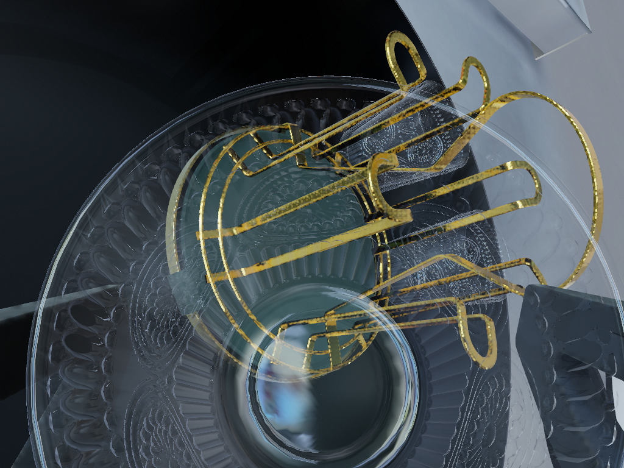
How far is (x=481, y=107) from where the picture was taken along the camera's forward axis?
0.297 m

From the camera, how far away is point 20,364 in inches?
2.37

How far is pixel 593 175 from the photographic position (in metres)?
0.210

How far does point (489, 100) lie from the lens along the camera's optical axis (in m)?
0.300

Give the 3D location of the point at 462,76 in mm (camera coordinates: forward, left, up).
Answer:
(283, -90, 94)

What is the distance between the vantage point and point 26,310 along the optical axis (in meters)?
0.064

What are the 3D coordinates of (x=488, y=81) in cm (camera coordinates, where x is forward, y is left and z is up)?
(30.4, -11.3, 9.7)

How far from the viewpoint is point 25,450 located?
72mm

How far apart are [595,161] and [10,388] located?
0.232 meters

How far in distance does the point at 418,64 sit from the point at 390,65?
0.089ft

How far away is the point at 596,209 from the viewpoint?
0.209m

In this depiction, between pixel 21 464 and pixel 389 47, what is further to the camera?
pixel 389 47

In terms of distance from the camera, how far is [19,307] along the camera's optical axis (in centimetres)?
6.6

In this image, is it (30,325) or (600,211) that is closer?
(30,325)

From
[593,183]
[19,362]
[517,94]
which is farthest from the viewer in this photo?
[517,94]
